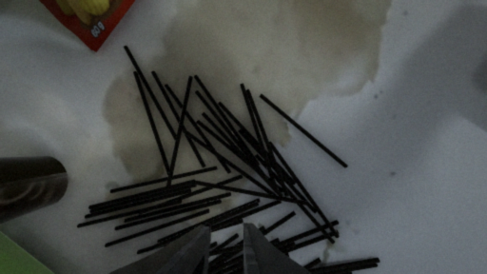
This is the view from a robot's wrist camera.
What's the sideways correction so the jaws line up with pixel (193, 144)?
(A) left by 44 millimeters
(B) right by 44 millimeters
(A) left by 44 millimeters
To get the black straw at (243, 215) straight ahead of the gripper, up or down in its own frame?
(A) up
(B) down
(B) down
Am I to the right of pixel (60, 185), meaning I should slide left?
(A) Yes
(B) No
(A) Yes
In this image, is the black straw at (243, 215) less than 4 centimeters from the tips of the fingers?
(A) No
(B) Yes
(A) No
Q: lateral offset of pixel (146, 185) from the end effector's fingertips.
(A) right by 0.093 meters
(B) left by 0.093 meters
(B) left by 0.093 meters
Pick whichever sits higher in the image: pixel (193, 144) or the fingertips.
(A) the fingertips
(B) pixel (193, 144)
(B) pixel (193, 144)
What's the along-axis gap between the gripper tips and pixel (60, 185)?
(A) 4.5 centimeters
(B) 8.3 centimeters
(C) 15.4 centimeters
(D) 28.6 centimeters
(B) 8.3 centimeters
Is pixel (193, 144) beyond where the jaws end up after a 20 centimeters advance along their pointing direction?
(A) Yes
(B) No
(B) No
